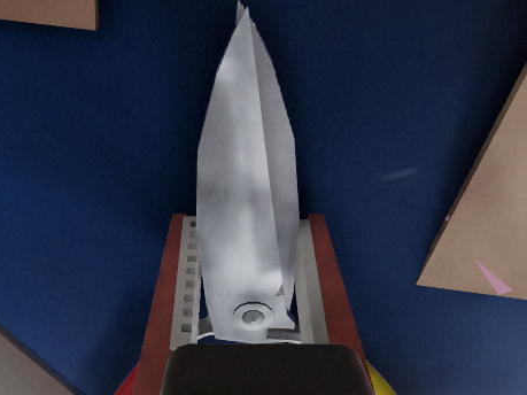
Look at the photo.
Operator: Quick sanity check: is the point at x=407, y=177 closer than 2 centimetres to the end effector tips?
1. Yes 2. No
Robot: 2.
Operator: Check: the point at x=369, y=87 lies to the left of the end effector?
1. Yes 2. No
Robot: 2.
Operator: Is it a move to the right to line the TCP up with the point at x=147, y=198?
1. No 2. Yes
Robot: 1.
